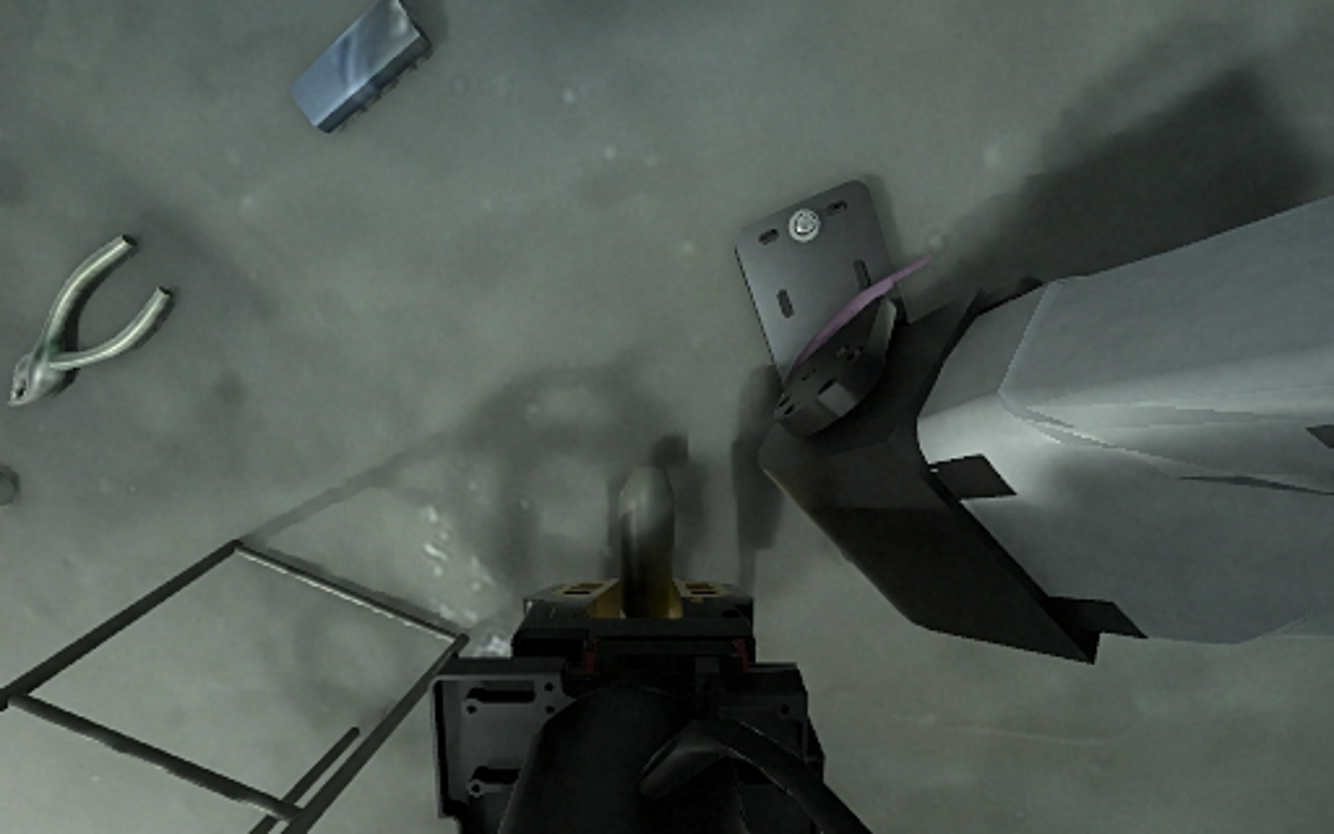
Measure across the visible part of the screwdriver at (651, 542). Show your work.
Actual size ≈ 2.4 cm
Edges: (620, 542), (674, 542)
Size in pixels = 674 - 620 = 54 px
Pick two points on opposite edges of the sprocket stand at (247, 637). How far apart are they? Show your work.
Actual size ≈ 13.6 cm
Edges: (179, 776), (285, 563)
Size in pixels = √((285 - 179)² + (776 - 563)²) = 238 px
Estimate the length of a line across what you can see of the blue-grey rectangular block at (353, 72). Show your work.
Actual size ≈ 8.2 cm
Edges: (307, 119), (414, 13)
Size in pixels = √((414 - 307)² + (119 - 13)²) = 151 px
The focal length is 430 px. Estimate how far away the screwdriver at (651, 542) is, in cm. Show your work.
Depth = focal length · actual size / size in pixels = 430 · 2.4 / 54 = 19.1 cm
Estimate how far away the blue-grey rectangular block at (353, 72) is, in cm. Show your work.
Depth = focal length · actual size / size in pixels = 430 · 8.2 / 151 = 23.4 cm
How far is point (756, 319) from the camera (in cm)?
24.0
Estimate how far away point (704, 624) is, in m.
0.126
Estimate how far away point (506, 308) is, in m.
0.256
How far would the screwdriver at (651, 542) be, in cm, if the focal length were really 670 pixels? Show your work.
Depth = focal length · actual size / size in pixels = 670 · 2.4 / 54 = 29.8 cm
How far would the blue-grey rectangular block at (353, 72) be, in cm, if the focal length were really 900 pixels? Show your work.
Depth = focal length · actual size / size in pixels = 900 · 8.2 / 151 = 48.9 cm
